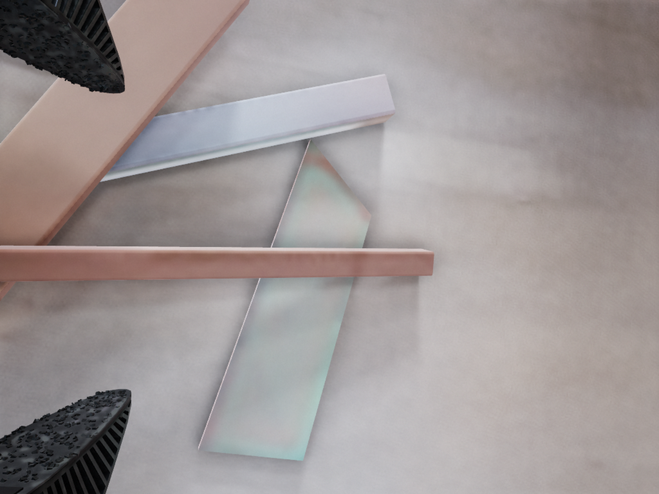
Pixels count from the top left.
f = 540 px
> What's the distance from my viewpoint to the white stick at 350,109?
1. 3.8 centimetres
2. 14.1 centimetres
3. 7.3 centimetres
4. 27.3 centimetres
4.
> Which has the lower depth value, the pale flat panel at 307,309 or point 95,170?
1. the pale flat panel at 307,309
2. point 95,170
2.
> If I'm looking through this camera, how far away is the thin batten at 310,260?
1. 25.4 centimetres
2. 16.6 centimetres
1.
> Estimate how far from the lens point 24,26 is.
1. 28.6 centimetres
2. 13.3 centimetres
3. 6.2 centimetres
2.
